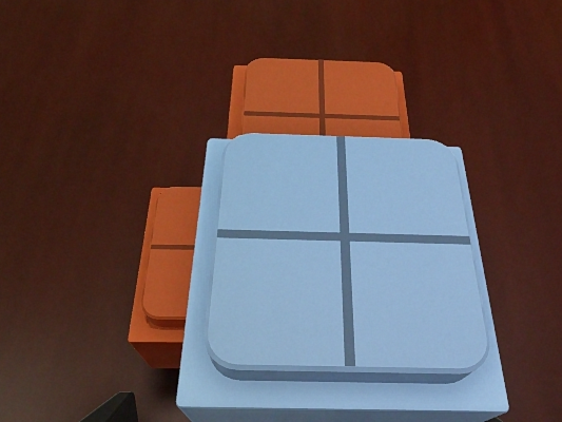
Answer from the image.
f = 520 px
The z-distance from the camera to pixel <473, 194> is 15 cm.
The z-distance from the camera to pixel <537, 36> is 19 cm.
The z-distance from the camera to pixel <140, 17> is 19 cm.
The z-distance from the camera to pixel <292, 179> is 6 cm.
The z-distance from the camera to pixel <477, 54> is 18 cm.
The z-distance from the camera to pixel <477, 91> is 17 cm.
